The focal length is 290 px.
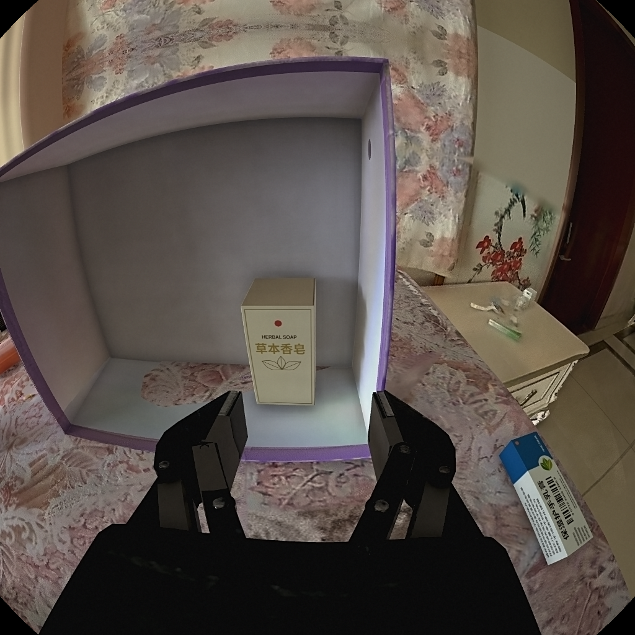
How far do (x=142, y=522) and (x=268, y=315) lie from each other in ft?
0.51

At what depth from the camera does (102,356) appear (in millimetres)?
279

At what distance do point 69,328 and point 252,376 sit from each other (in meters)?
0.21

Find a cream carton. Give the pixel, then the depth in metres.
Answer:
(275, 328), 0.205 metres

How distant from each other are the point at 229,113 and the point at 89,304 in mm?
252

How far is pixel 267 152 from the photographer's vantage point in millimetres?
205

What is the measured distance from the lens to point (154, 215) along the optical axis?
225 millimetres

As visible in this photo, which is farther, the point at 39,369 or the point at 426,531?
the point at 39,369

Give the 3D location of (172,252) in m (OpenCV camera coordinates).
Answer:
(-0.134, -0.060, 0.242)

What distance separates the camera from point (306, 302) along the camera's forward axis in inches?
7.86

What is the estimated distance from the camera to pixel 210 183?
0.21 m

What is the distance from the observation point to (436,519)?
61mm

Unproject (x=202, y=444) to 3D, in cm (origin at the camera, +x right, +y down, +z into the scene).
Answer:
(-3.9, 4.3, 8.8)

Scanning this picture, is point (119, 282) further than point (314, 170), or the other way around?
point (119, 282)

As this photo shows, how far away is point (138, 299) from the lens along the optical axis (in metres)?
0.26

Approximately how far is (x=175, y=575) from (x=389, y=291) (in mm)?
133

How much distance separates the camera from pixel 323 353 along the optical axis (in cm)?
29.2

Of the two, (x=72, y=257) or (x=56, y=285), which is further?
(x=72, y=257)
